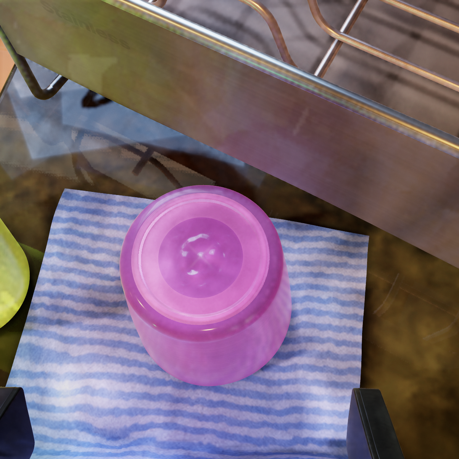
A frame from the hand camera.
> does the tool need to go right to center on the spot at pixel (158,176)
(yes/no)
No
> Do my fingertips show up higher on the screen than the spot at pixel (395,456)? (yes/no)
Yes
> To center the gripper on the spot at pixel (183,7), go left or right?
Left
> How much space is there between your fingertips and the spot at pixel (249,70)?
9.6 centimeters
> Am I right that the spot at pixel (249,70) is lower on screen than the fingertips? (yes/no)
No
